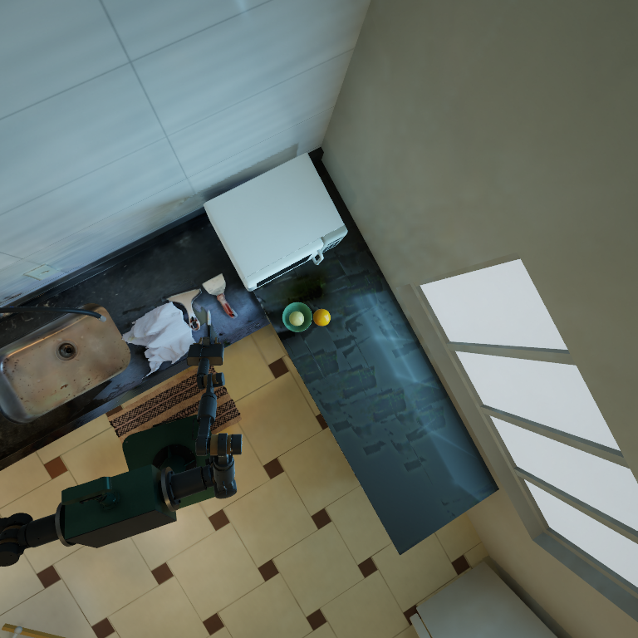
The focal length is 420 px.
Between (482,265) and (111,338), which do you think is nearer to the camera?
(482,265)

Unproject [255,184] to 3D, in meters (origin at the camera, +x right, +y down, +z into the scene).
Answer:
(-0.246, -0.519, 1.630)

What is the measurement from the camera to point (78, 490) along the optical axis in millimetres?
1378

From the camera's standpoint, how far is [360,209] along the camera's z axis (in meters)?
1.821

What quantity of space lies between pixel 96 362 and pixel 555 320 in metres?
1.879

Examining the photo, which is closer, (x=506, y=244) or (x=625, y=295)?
(x=625, y=295)

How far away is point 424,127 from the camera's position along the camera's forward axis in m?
1.093

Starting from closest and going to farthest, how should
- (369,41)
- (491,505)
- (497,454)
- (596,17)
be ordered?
(596,17) < (369,41) < (497,454) < (491,505)

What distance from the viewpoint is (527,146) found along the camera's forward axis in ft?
2.692

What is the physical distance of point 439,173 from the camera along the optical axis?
1.141 meters

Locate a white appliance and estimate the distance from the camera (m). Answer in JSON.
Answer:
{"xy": [258, 247], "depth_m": 1.628}

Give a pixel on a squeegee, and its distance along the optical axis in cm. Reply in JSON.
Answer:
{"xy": [179, 298], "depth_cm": 185.4}

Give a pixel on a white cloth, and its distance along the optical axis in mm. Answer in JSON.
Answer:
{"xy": [147, 331], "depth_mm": 1780}

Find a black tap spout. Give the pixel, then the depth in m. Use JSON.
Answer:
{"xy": [14, 309], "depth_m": 1.489}

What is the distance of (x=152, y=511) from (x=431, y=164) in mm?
1480

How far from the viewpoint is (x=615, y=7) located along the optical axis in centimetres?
56.7

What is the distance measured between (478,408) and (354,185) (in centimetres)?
114.3

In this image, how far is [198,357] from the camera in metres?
1.710

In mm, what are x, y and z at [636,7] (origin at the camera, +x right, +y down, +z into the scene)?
(411, -403, 545)

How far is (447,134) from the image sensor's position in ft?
3.361

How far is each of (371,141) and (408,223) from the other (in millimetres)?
299

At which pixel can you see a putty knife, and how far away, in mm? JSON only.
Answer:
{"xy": [215, 282], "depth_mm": 1887}
